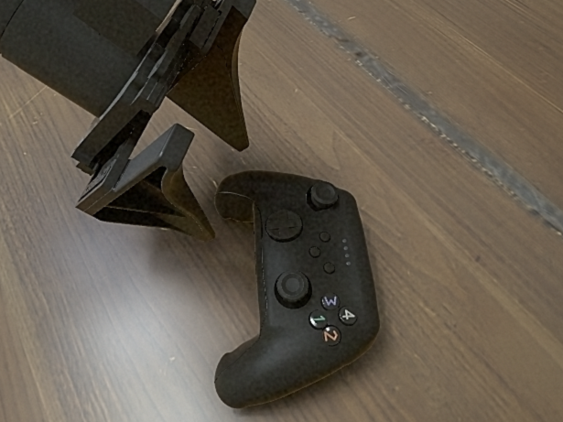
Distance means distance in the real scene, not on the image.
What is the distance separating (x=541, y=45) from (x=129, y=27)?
1.419 ft

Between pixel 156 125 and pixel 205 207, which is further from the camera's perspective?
pixel 156 125

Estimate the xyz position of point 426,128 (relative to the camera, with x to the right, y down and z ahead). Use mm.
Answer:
(123, -72, 392)

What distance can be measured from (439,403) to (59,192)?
311 millimetres

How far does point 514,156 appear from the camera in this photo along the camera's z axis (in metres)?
0.38

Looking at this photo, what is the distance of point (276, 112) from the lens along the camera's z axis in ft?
1.31

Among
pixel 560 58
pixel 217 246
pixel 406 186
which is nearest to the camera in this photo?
pixel 217 246

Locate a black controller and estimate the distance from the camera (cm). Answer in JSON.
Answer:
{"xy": [320, 230], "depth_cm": 29.5}

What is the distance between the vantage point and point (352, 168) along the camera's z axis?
1.221 feet

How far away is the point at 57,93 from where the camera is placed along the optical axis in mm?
410

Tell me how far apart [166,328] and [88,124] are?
0.20m

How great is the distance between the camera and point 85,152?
0.25 m

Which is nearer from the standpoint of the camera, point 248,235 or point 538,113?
point 248,235

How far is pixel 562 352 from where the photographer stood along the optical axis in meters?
0.31

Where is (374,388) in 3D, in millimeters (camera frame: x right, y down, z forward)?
(57, 108, 297)

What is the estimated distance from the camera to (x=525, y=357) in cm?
30.6

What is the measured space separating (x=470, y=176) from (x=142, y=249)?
26.2 cm

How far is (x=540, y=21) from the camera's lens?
456 mm
